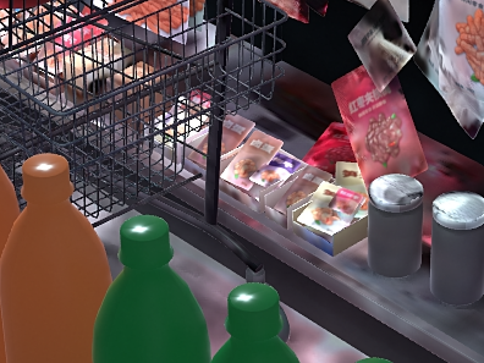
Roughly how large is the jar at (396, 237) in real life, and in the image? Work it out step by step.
Actual size ~ 17.0 cm
Opposite edges: (396, 173), (396, 278)
Size in pixels = 278 - 173 = 105 px
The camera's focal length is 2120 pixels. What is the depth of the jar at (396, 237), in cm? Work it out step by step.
Distance from the camera = focal length * actual size / size in pixels = 2120 * 17.0 / 105 = 343.2 cm
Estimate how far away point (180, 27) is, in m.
3.70
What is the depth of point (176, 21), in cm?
370.2
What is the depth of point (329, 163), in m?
3.64
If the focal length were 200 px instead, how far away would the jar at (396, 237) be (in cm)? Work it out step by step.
Distance from the camera = focal length * actual size / size in pixels = 200 * 17.0 / 105 = 32.4 cm
